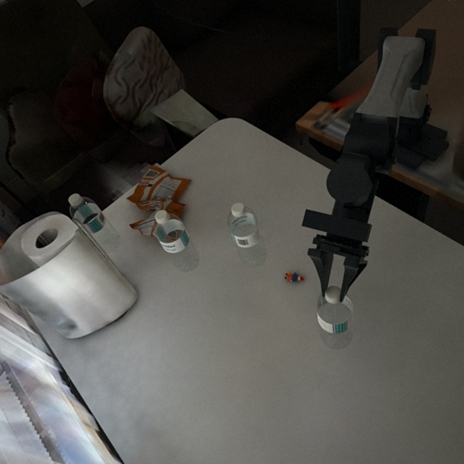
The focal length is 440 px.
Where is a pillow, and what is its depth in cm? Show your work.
Pixel: (132, 73)
Edge pixels: (130, 132), (160, 40)
Size in the image = √((160 - 130)² + (132 - 40)²) = 97 px
Real size ≈ 37.2 cm
Distance = focal length · real size / size in the image = 440 · 37.2 / 97 = 168.7 cm
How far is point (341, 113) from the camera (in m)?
1.30
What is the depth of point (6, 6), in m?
1.77
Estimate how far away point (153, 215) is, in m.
1.10
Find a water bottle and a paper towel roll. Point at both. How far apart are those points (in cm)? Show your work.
Water bottle: pixel (332, 320), depth ≈ 75.7 cm
Paper towel roll: pixel (45, 277), depth ≈ 81.7 cm
Gap across the image ≈ 52.1 cm
Depth gap = 81.7 - 75.7 = 6.0 cm
Straight-line distance = √(gap across the image² + depth gap²) = √(52.1² + 6.0²) = 52.4 cm
